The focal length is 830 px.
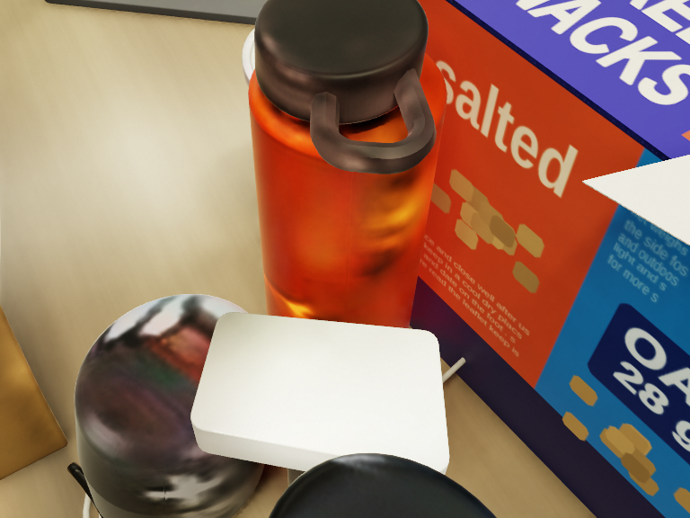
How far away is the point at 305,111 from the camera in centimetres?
31.1

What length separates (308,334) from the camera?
36.2 cm

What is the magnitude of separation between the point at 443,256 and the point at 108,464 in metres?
0.198

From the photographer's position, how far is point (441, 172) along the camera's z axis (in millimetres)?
406

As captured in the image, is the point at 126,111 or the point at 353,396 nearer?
the point at 353,396

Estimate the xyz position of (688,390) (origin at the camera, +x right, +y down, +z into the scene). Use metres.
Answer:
(0.141, 0.054, 0.340)

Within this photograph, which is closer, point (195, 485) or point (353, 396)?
point (353, 396)

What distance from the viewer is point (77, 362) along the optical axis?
502mm

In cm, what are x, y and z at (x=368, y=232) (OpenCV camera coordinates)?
(1.0, -1.2, 36.2)

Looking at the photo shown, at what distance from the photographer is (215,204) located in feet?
1.899

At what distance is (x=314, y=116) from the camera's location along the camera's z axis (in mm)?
298

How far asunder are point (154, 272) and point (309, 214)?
0.220 meters

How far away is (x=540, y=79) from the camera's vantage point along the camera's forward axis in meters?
0.318

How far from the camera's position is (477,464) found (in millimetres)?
471

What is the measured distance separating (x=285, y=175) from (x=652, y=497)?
236 mm

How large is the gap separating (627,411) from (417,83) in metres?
0.187

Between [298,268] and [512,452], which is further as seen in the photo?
[512,452]
